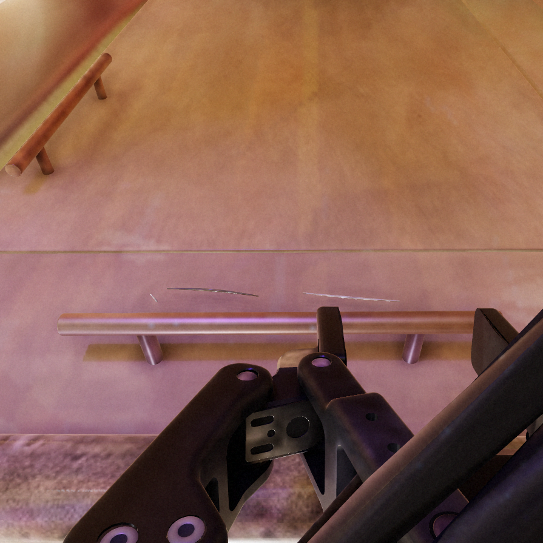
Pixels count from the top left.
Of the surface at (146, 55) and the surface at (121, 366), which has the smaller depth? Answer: surface at (121, 366)
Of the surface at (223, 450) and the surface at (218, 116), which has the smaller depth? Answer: surface at (223, 450)
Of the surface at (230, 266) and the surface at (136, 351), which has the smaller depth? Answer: surface at (136, 351)
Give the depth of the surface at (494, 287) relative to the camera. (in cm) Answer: 26.1
